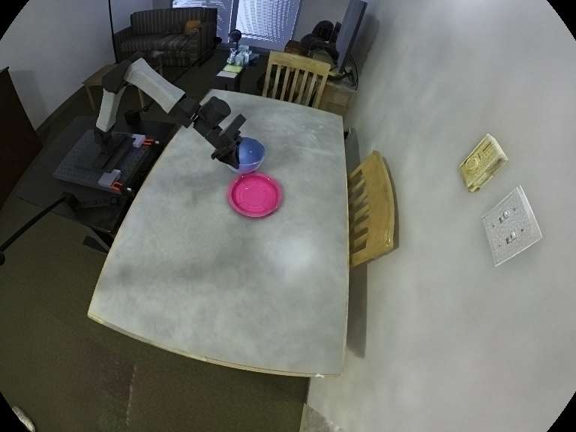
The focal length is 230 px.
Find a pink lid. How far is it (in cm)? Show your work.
Pixel: (266, 193)
Edges: (228, 194), (281, 194)
Size in pixels = 281 - 228 = 53 px
Actual size ≈ 17.7 cm
Distance = focal length · actual size / size in pixels = 230 · 17.7 / 53 = 76.8 cm
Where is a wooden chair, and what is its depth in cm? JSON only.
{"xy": [315, 65], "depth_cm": 132.9}
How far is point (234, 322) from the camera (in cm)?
55.3
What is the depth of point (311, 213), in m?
0.785
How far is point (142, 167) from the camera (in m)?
0.779
